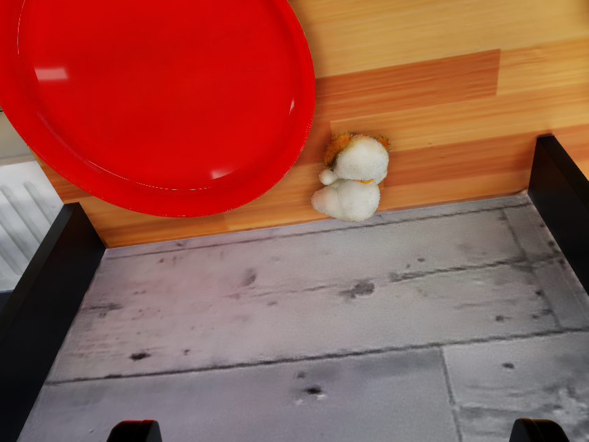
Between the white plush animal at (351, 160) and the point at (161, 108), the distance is 0.122 meters.
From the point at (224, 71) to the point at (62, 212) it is 0.162 meters.
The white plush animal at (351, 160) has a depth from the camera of 0.281 meters.
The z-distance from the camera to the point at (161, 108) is 0.290 meters.
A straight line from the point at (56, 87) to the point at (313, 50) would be 0.157 meters long.
